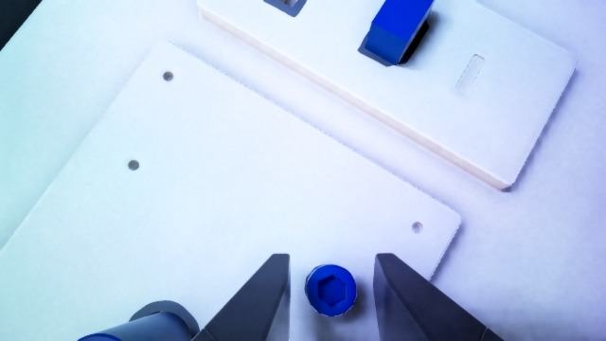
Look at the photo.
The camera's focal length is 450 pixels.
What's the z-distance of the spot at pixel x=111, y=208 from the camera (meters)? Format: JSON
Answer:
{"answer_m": 0.134}
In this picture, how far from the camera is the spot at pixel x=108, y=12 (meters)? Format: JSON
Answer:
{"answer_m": 0.157}
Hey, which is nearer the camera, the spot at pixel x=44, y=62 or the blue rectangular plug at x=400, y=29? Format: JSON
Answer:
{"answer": "blue rectangular plug at x=400, y=29"}
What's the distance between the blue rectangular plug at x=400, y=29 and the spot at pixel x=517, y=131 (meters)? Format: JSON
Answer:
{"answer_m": 0.049}
